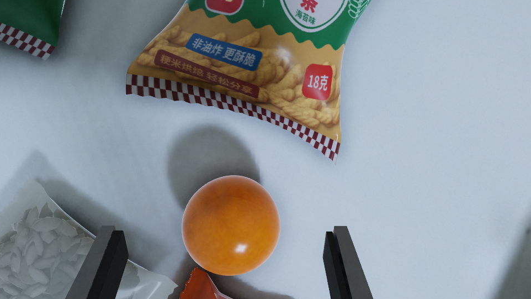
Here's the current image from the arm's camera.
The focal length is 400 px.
| L/R of the point at (x=29, y=103) w.r.t. gripper | left |
| TCP approach distance the orange mandarin | 0.03 m |
| move to the point at (x=238, y=290) in tool frame | 0.00 m right, 0.08 m down, 0.04 m forward |
| the point at (x=29, y=103) depth value | 0.21 m |
